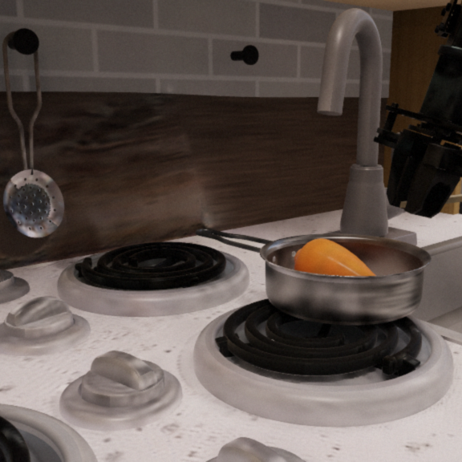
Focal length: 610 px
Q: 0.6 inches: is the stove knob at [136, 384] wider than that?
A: yep
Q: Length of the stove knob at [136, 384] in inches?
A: 1.4 inches
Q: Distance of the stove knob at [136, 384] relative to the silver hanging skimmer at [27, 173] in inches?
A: 10.1 inches
